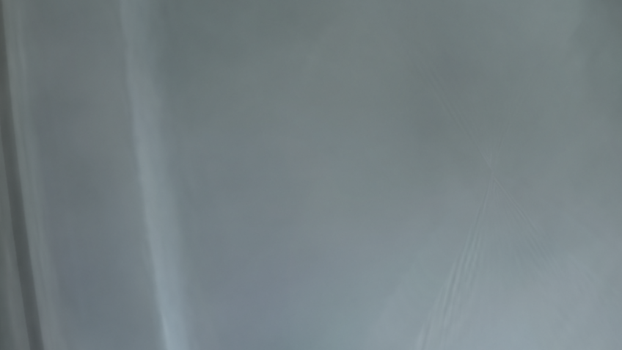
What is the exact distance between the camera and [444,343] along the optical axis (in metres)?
0.315

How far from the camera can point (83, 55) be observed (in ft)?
0.620

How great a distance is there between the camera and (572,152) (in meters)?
0.445

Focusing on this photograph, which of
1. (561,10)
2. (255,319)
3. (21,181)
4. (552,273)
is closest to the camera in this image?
(21,181)

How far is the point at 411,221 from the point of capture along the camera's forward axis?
0.314m

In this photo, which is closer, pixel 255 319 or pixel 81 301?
pixel 81 301

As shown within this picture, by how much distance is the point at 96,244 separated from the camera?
0.602 feet

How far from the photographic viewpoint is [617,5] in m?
0.513

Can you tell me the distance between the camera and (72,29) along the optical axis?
0.188 meters

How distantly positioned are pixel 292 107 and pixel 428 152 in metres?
0.099

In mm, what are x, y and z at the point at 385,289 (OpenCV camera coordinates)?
(34, 52, 291)

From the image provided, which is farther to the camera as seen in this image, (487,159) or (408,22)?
(487,159)

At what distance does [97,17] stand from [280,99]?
8.5 cm

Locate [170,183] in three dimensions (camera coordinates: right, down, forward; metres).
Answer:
(-0.047, 0.003, 0.212)

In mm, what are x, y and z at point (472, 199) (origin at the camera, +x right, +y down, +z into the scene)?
(90, 14, 356)

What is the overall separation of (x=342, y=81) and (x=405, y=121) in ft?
0.161

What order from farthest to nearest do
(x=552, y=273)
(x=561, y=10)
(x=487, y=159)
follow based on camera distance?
(x=561, y=10), (x=552, y=273), (x=487, y=159)

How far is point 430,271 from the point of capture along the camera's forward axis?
0.318 m

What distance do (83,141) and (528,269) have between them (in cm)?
28.8

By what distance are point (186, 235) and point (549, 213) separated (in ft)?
0.914

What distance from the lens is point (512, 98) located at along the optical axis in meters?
0.399

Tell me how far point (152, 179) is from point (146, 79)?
34 mm

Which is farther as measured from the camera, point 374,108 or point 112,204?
point 374,108
